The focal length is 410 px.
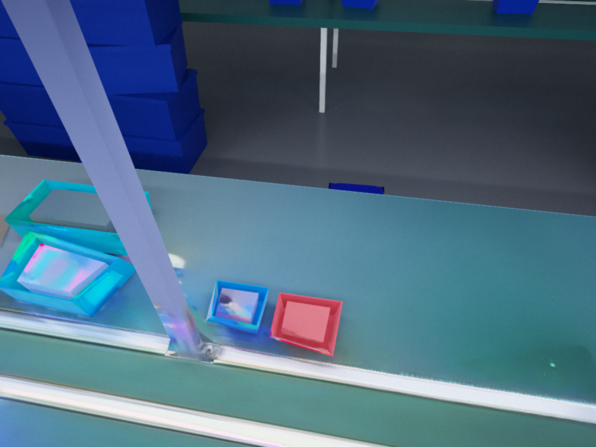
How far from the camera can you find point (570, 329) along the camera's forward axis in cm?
103.4

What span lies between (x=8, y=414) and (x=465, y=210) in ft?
4.480

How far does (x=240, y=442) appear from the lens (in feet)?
2.834

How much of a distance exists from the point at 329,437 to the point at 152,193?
99.1cm

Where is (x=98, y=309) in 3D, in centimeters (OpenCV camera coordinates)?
(-53.7, 23.1, 109.8)

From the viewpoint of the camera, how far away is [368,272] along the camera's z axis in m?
1.176

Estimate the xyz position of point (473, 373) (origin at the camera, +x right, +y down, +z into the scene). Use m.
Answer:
(0.412, 0.352, 0.958)

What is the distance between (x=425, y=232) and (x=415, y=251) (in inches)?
3.59

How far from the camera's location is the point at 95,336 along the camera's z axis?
1048 millimetres

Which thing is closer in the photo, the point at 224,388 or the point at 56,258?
the point at 224,388

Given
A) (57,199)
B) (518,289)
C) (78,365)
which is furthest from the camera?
(57,199)

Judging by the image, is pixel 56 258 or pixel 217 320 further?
pixel 56 258

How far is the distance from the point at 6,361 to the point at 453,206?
4.434 feet

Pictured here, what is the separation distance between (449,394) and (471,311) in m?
0.249

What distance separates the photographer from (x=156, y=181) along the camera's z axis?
4.881 feet

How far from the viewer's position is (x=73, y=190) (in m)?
1.334

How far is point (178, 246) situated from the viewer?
1.260 m

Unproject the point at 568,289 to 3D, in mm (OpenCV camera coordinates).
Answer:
(744, 181, 1120)

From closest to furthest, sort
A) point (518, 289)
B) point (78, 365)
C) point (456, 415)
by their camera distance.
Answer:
point (456, 415) < point (78, 365) < point (518, 289)

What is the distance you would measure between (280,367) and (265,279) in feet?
0.886

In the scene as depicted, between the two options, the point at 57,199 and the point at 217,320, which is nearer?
the point at 217,320

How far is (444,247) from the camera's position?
123.8 centimetres

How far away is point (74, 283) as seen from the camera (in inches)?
41.95
